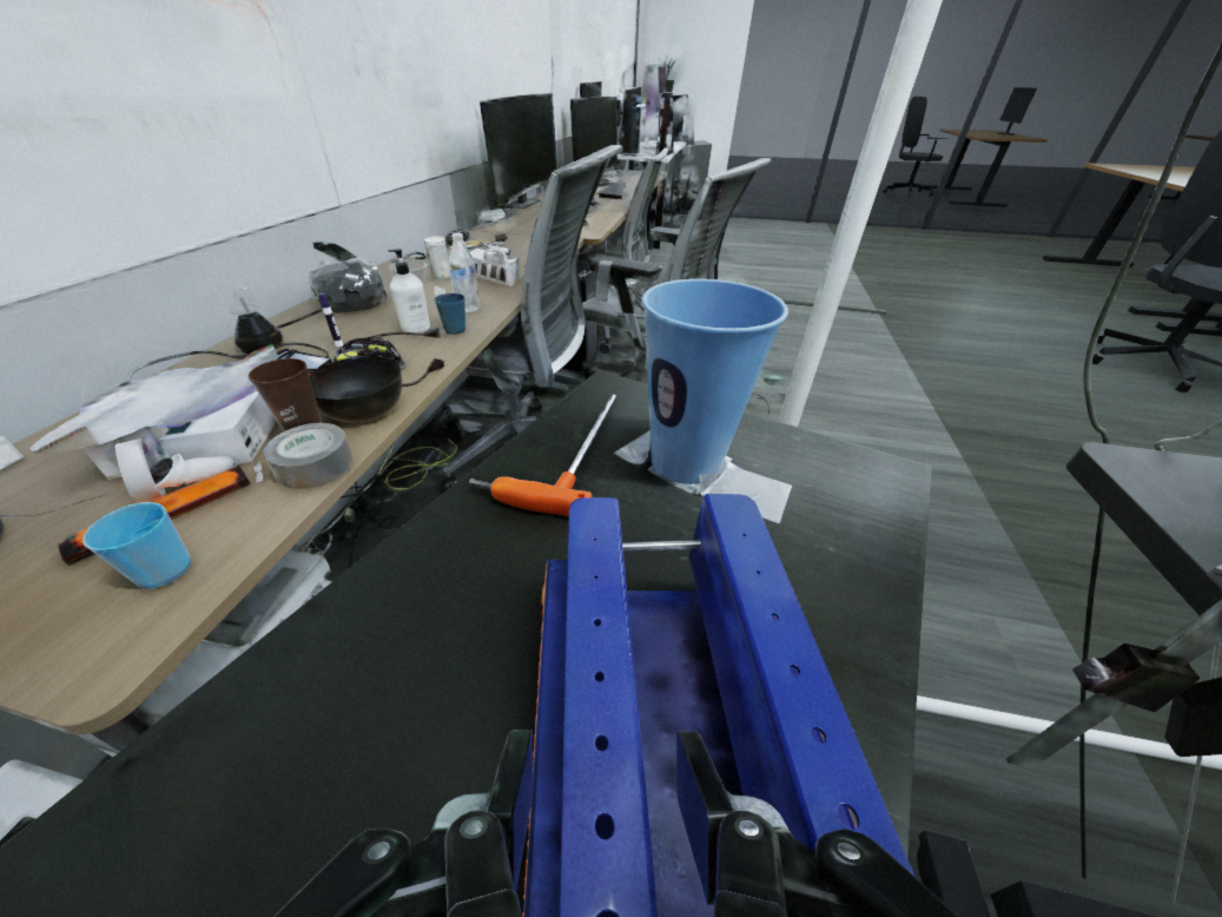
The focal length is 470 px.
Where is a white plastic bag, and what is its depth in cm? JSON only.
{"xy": [158, 400], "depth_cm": 75.1}
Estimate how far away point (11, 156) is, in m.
0.784
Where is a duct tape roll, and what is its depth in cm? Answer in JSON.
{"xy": [312, 468], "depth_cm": 71.5}
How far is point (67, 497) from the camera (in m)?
0.715
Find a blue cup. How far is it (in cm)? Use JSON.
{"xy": [717, 329], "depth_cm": 26.9}
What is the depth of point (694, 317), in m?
0.350
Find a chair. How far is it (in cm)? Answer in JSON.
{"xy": [554, 248], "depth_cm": 131.0}
